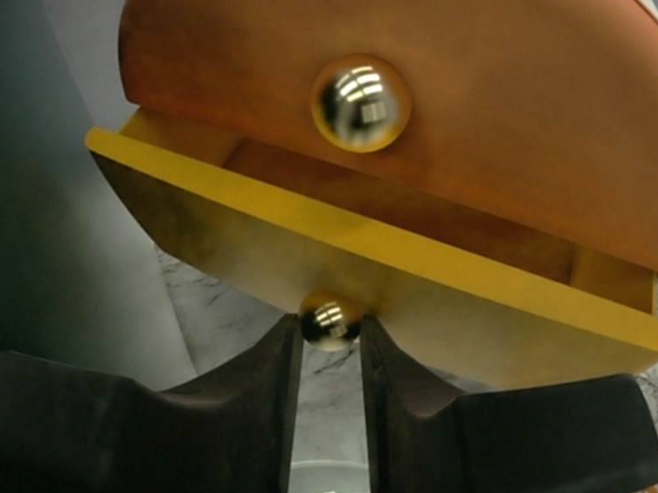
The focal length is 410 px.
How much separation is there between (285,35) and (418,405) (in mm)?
85

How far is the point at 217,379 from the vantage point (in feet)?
0.268

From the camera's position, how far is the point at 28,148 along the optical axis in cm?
10.9

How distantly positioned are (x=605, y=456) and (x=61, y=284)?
0.441ft

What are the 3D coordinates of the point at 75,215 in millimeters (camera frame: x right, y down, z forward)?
(-102, -11, 142)

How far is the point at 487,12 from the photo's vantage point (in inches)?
2.51

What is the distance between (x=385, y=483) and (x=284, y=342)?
0.168ft

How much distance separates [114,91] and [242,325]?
24.5cm

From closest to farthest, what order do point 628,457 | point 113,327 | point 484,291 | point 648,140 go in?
point 628,457
point 648,140
point 484,291
point 113,327

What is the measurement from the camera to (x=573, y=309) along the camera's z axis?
0.314ft

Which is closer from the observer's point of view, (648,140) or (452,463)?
(452,463)

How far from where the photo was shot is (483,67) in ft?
0.243

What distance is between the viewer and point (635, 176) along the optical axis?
0.251 feet

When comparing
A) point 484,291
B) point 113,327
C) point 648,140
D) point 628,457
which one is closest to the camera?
point 628,457

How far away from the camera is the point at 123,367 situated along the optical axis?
0.443ft

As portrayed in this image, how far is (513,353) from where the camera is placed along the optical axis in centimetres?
12.3

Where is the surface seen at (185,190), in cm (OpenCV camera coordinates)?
(-4.5, -1.7, 12.2)

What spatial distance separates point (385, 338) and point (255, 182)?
6.0 cm

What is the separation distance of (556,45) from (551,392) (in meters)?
0.064

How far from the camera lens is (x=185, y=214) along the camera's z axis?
140 mm

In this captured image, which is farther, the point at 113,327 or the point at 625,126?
the point at 113,327

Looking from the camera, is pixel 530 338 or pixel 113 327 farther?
pixel 113 327

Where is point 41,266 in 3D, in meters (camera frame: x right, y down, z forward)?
(-0.083, 0.007, 0.098)
